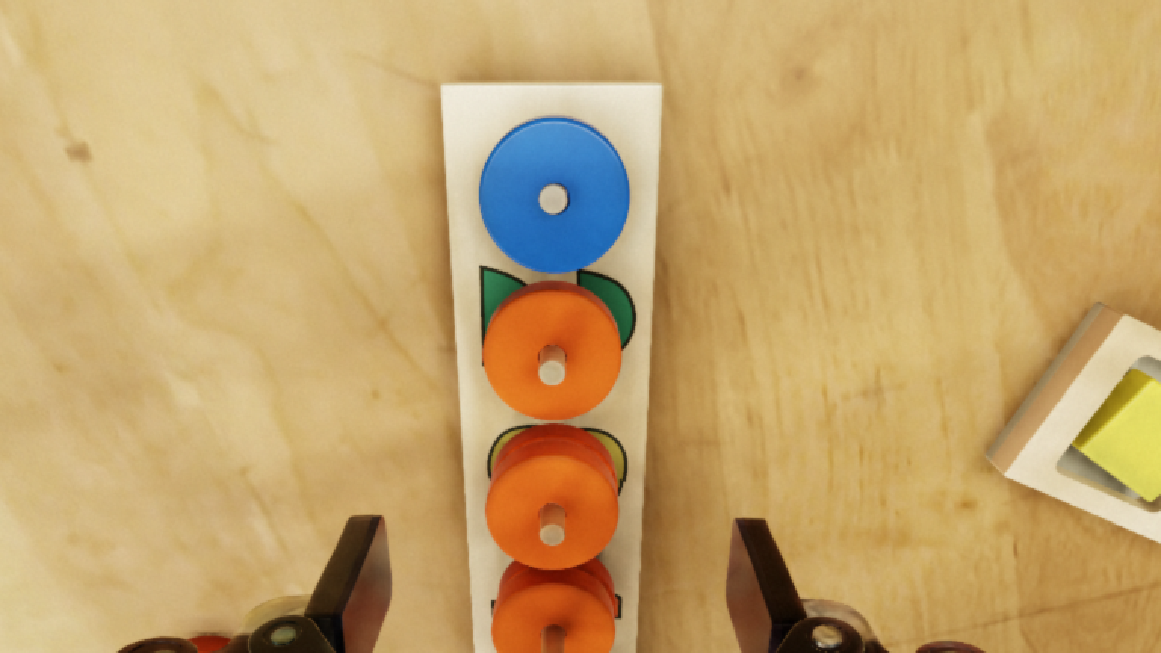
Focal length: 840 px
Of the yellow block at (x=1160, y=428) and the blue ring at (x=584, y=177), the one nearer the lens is the blue ring.
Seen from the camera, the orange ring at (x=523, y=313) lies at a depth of 0.214 m.
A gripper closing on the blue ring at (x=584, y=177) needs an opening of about 0.036 m.
